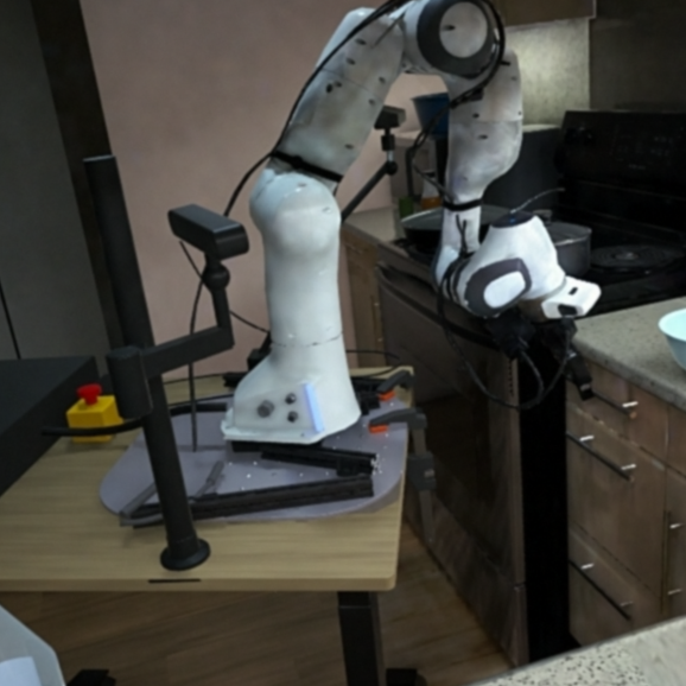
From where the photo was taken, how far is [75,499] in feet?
3.777

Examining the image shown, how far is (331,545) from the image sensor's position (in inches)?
38.35

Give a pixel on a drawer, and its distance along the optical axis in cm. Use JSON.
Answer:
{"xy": [613, 505], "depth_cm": 149.3}

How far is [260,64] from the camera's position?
9.019 feet

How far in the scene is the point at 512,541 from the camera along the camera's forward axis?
1.662 m

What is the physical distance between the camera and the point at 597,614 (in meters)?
1.636

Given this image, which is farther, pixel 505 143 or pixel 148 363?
pixel 505 143

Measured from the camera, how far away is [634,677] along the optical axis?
26.31 inches

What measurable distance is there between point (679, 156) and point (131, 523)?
4.796 feet

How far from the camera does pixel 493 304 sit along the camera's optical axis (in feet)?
3.995

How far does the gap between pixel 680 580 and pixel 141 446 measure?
0.948 m

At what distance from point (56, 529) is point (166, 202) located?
1.899 meters

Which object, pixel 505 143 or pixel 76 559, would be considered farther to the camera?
pixel 505 143

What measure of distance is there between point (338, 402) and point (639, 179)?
1158mm

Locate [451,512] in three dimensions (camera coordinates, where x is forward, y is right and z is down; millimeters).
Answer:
(2014, 284, 442)

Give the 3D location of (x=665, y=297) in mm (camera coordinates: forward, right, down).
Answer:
(1590, 661, -94)

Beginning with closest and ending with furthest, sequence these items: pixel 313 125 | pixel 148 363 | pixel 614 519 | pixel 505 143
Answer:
pixel 148 363 → pixel 313 125 → pixel 505 143 → pixel 614 519

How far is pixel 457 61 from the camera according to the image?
3.394ft
